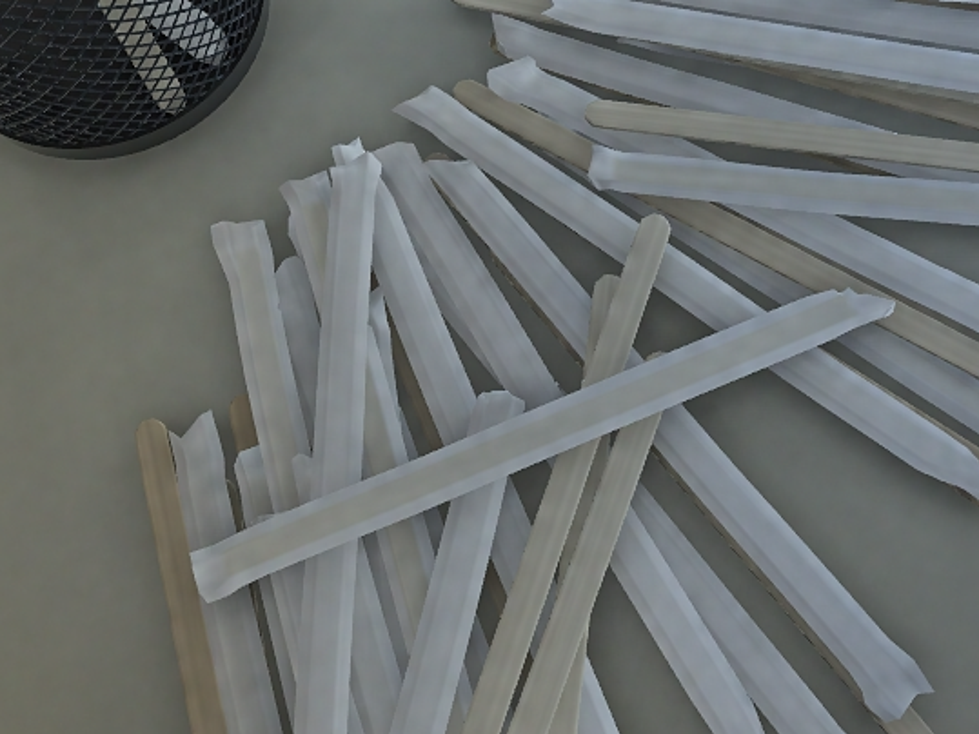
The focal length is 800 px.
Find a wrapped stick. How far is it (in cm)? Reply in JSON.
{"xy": [956, 75], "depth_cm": 18.1}
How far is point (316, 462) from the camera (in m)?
0.16
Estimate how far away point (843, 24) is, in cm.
19.0
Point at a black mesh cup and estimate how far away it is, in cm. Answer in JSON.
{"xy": [48, 80], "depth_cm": 19.7}
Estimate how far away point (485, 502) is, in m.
0.16
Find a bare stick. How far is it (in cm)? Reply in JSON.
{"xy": [536, 589], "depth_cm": 15.6}
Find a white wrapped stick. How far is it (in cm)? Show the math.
Position in the image: (269, 555)
Endpoints: (196, 579), (869, 294)
Size in pixels = √((869 − 196)² + (579 − 294)²) = 731 px
Real size ≈ 14.7 cm
Distance from the camera = focal length × real size / size in pixels = 800 × 14.7 / 731 = 16.1 cm
